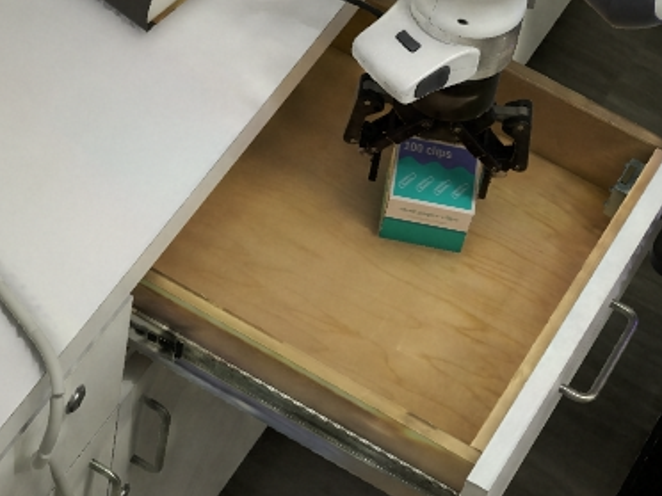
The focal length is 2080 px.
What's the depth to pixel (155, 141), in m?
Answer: 1.60 m
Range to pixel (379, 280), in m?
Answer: 1.75 m
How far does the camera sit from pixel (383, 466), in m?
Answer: 1.62 m
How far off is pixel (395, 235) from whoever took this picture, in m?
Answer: 1.77 m
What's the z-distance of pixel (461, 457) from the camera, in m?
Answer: 1.56 m
